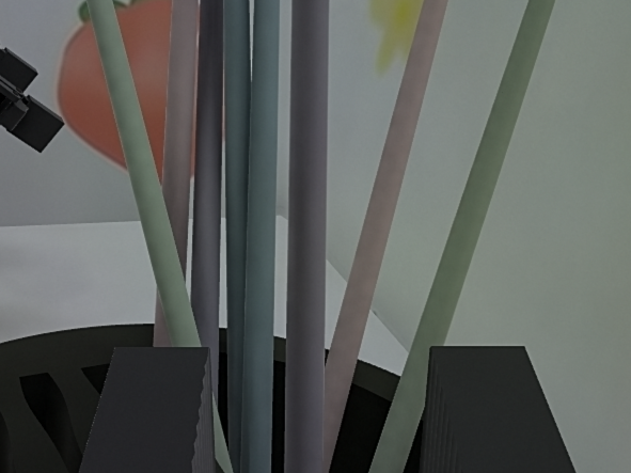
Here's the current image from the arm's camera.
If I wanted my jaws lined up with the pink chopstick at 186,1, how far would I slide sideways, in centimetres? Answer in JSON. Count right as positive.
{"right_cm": -2.0}
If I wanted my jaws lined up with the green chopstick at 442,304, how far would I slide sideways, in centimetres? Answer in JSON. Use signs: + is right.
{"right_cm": 2.4}
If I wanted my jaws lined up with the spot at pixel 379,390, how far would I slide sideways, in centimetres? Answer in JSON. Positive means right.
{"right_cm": 1.6}
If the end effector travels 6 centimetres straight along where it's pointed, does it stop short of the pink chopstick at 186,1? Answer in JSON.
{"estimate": true}
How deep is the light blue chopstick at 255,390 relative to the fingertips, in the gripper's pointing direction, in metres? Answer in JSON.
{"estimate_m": 0.087}
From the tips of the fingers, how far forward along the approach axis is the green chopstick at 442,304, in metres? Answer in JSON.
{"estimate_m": 0.076}
